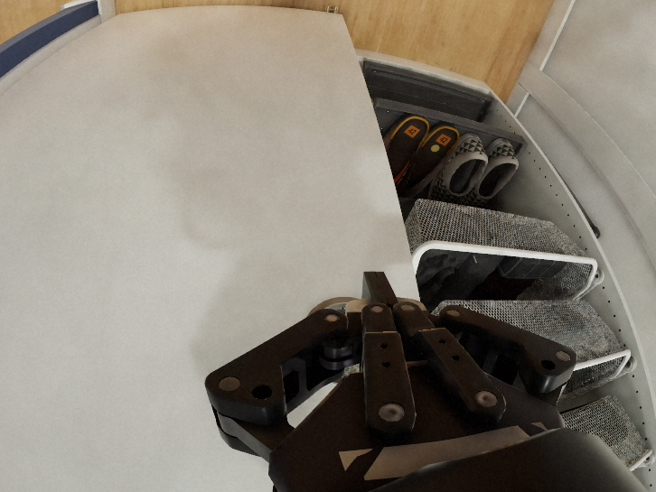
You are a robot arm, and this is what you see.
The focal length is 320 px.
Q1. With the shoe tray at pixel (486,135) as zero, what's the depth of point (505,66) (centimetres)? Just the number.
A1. 14.5

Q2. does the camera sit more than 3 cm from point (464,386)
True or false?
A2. True

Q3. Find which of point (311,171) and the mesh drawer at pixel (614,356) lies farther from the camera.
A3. mesh drawer at pixel (614,356)

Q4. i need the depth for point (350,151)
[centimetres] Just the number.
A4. 31.7

